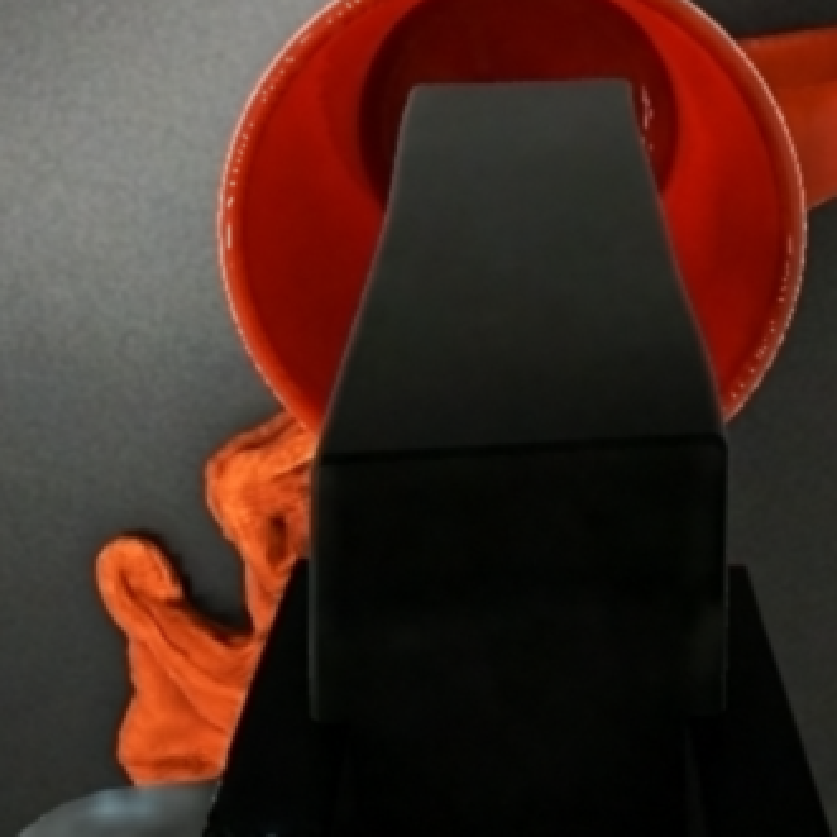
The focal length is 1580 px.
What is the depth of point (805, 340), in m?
0.364
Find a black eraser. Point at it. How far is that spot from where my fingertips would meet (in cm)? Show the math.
Where the fingertips would meet: at (520, 675), depth ≈ 12.1 cm
Black eraser: at (436, 471), depth ≈ 9.2 cm
Ahead = object depth − fingertip depth = 9.2 − 12.1 = -2.9 cm
Right of the fingertips ≈ -0.5 cm
Down from the fingertips ≈ -1.9 cm
Total distance = √(ahead² + right² + down²) = √((-2.9)² + (-0.5)² + (-1.9)²) = 3.5 cm
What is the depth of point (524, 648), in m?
0.095
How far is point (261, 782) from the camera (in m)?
0.089
